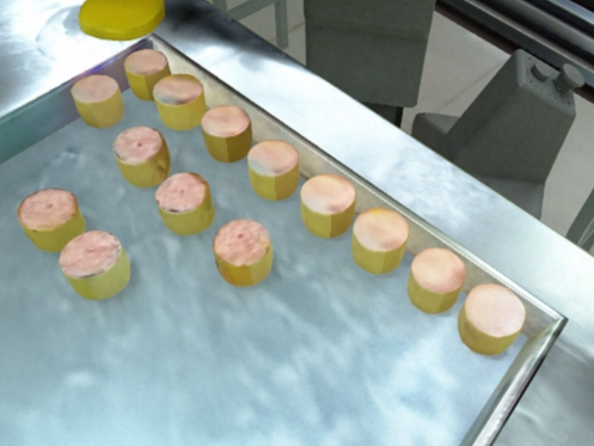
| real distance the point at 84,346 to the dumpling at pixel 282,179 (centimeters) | 17.2 |
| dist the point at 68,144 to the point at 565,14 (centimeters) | 91.1 |
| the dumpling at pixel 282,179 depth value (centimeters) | 43.6 |
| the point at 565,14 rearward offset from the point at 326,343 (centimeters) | 63.9 |
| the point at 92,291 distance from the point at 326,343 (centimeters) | 15.5 |
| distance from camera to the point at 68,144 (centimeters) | 50.0 |
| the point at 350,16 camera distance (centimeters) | 69.4 |
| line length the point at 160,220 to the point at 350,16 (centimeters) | 38.4 |
